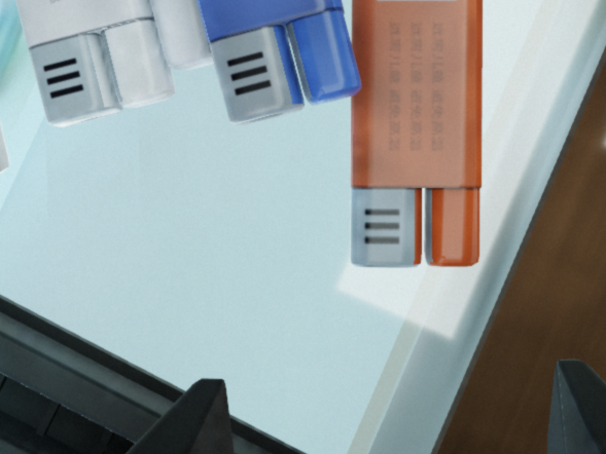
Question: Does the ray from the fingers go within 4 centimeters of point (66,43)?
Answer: No.

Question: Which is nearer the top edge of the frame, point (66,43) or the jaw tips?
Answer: Point (66,43).

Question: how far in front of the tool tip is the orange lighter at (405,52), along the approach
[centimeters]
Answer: Approx. 8.5 centimeters.

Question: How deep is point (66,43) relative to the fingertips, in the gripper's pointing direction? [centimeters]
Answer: Approx. 8.5 centimeters.

